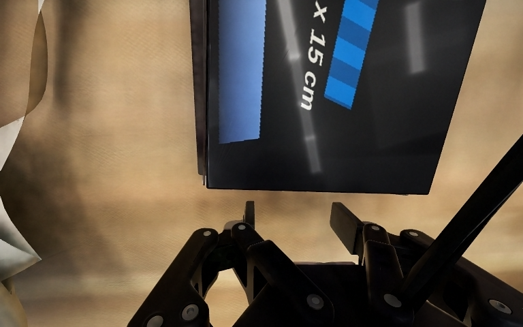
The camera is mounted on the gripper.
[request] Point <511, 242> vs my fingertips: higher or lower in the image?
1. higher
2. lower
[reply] 2
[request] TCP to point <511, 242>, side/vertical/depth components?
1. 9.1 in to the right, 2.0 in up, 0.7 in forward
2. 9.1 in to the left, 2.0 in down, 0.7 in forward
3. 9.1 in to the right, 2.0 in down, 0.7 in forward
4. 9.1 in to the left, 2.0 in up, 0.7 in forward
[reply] 3
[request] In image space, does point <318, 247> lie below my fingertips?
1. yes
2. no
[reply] 1
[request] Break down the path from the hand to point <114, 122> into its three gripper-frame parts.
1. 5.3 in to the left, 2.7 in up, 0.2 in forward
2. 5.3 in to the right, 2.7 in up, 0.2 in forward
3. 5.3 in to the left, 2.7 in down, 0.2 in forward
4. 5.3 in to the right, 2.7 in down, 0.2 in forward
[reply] 1
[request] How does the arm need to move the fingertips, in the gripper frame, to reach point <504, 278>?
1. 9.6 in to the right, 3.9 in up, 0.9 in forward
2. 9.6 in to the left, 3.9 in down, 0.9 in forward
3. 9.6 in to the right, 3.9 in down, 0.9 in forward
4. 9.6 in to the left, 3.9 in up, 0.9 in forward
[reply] 3
